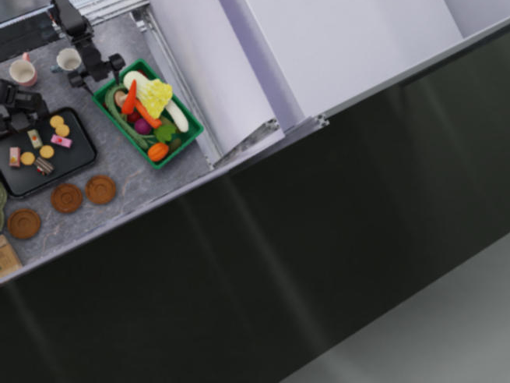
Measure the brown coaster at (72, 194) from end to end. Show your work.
Real span ≈ 10.9 cm
Edges: (66, 183), (66, 212)
Span in pixels = 212 − 183 = 29 px
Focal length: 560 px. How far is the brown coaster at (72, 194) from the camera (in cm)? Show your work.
Depth = focal length × real span / span in pixels = 560 × 10.9 / 29 = 210.5 cm
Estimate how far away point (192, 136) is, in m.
2.18
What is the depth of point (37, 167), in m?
2.07
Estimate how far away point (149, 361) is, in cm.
283.0
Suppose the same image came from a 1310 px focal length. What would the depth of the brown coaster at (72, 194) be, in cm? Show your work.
Depth = focal length × real span / span in pixels = 1310 × 10.9 / 29 = 492.4 cm
